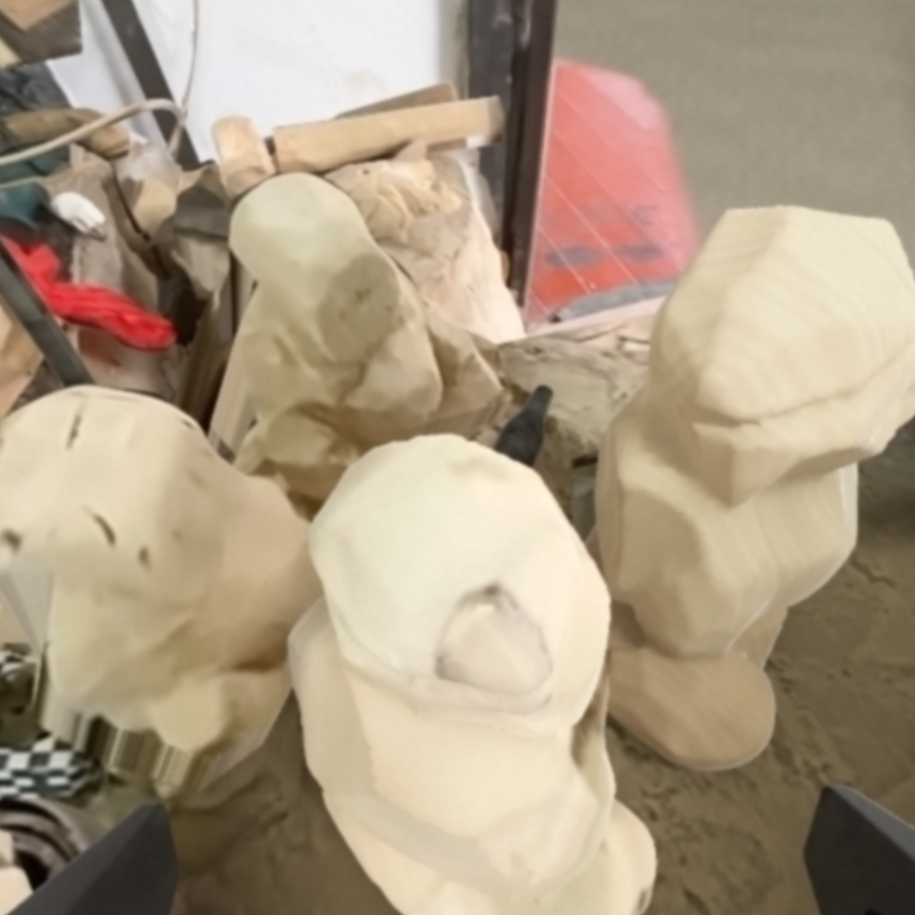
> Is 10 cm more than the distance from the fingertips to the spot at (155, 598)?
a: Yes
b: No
b
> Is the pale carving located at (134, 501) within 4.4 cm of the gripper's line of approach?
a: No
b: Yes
a
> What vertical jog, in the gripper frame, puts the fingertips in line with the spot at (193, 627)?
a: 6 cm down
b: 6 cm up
a
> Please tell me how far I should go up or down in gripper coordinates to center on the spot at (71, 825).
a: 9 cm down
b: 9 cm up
a
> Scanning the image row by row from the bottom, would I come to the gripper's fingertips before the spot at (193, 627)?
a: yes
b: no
a
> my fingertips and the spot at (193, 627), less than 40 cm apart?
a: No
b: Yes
b
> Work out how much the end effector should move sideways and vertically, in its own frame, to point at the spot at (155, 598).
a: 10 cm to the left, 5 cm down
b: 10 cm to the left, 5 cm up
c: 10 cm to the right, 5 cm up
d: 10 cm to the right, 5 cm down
a
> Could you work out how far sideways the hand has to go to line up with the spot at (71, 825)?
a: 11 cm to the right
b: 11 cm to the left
b
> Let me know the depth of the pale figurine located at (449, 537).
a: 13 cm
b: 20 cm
a
